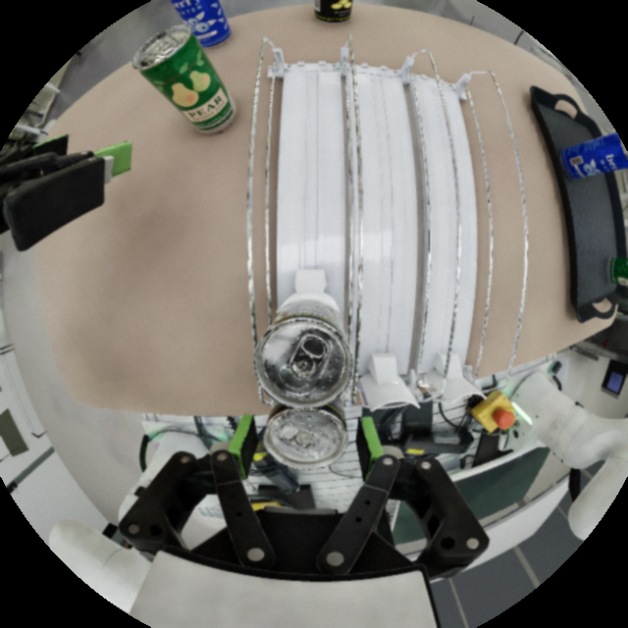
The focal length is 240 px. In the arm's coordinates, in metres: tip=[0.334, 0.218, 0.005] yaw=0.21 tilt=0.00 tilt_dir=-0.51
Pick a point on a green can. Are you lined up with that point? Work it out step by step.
Green can: pixel (190, 77)
Where the gripper would land: (310, 371)
Gap right in the image ≈ -0.093 m
Gap up in the image ≈ 0.265 m
Image right, in the arm's axes = (cos(yaw), sin(yaw)) = (cos(0.21), sin(0.21)) = (0.978, 0.208)
Image up, in the arm's axes = (-sin(yaw), cos(yaw)) = (-0.208, 0.978)
Move = gap right × image right + gap up × image up = -0.093 × (0.978, 0.208) + 0.265 × (-0.208, 0.978) = (-0.146, 0.240) m
Target = tip + move = (0.334, 0.218) + (-0.146, 0.240) = (0.188, 0.458) m
Length of the move = √((-0.146)² + 0.240²) = 0.281 m
Lined up (within 0.02 m)? 0.281 ≥ 0.02, so no
